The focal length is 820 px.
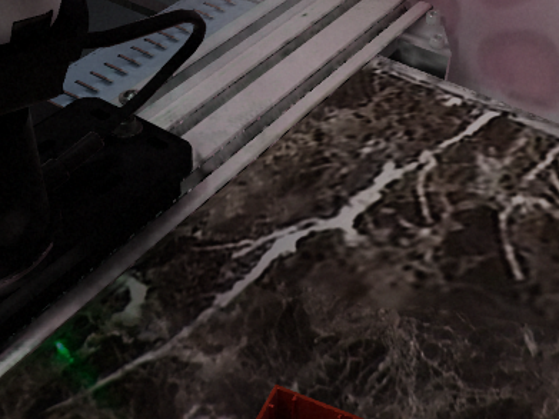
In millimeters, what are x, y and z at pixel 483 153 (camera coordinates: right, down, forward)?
(102, -28, 407)

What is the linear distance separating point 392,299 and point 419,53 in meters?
0.205

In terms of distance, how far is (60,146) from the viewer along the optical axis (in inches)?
14.56

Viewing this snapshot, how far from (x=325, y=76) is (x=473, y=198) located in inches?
5.14

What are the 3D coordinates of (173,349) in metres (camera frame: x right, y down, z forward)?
(-0.040, 0.053, 0.313)

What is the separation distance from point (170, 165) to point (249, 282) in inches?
2.59

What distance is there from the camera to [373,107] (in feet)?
1.424

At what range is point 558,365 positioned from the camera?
311mm

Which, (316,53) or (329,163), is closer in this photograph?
(329,163)

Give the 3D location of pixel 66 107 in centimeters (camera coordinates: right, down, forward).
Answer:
(-10.1, -4.8, 39.1)

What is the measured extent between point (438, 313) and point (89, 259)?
0.146 metres

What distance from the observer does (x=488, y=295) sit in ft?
1.104

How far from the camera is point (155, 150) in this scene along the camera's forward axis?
370 mm

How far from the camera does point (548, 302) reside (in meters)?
0.334

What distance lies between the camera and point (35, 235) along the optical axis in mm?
310

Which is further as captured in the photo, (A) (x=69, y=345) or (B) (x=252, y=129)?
(B) (x=252, y=129)

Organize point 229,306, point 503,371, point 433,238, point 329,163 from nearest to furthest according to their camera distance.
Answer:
point 503,371, point 229,306, point 433,238, point 329,163

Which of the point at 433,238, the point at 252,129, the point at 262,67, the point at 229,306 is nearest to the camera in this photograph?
the point at 229,306

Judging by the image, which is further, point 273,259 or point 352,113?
point 352,113

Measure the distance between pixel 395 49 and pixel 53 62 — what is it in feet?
0.985

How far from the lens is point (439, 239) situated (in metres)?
0.361

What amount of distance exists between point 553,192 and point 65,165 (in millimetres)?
224

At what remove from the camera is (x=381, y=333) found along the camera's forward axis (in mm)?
320
